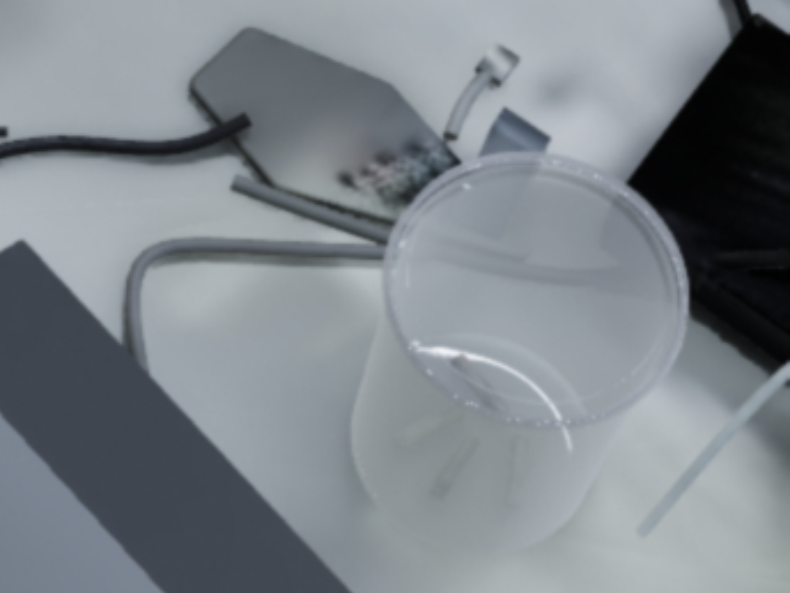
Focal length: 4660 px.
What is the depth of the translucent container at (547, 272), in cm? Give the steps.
Physical size ≈ 10.6 cm
Edge pixels: (382, 269), (621, 427)
Size in pixels = √((621 - 382)² + (427 - 269)²) = 287 px
Distance from the camera = focal length × physical size / size in pixels = 4660 × 10.6 / 287 = 172.1 cm
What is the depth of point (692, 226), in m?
1.812
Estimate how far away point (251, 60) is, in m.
1.847
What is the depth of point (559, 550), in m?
1.771
